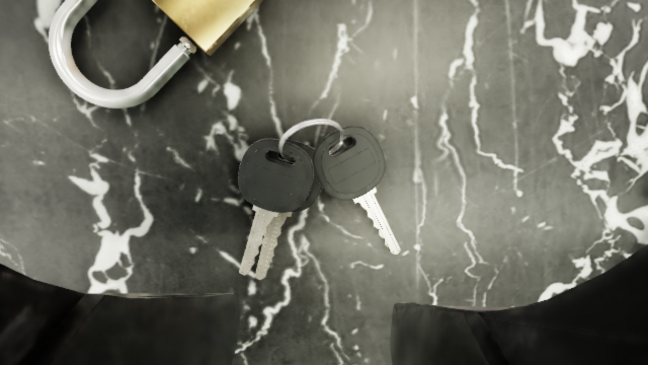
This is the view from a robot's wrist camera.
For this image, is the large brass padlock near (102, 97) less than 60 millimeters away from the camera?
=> Nope
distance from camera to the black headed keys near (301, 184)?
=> 144 millimeters
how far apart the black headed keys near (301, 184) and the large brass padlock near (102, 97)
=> 73 millimeters
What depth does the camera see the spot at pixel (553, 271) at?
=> 172 millimeters
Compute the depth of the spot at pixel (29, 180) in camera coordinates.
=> 146 millimeters
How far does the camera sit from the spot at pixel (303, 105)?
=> 150 millimeters
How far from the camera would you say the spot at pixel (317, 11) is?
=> 145 millimeters
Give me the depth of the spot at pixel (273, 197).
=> 146 millimeters
